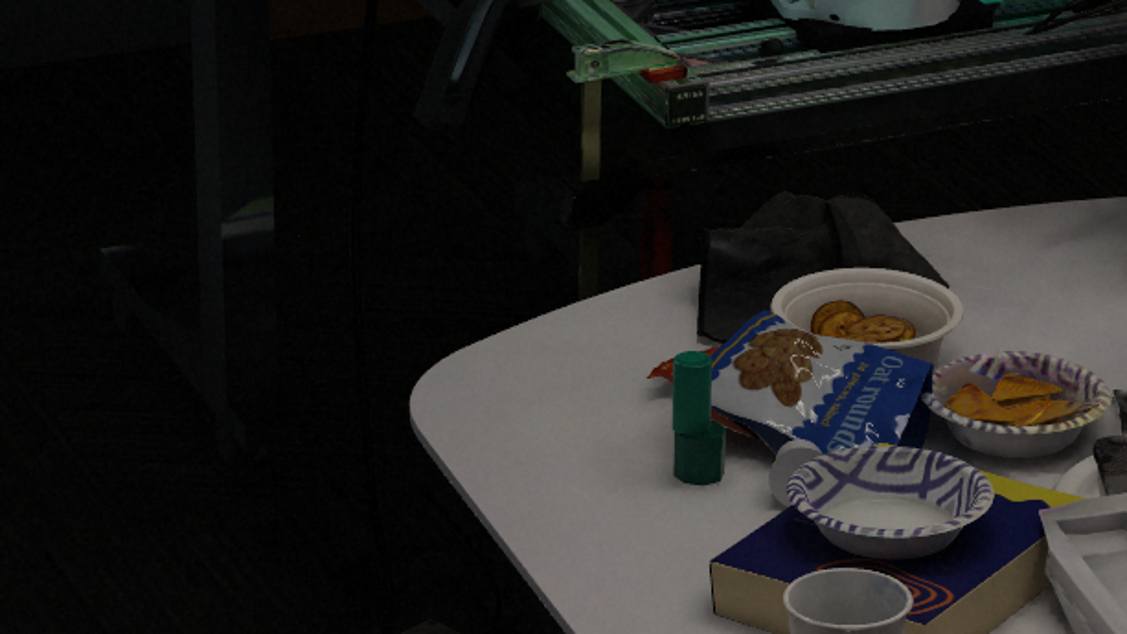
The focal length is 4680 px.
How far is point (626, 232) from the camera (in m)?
5.889
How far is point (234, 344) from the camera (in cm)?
511.9
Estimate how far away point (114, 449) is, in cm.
528.8
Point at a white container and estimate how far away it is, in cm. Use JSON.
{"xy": [1105, 550], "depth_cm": 347.4}
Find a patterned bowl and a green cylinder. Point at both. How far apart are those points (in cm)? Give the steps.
Patterned bowl: pixel (881, 506), depth ~ 349.5 cm
Green cylinder: pixel (688, 414), depth ~ 359.4 cm
Gap across the image ~ 16.6 cm
Depth gap = 359.4 - 349.5 = 9.9 cm
Distance = sqrt(gap across the image**2 + depth gap**2) = sqrt(16.6**2 + 9.9**2) = 19.3 cm
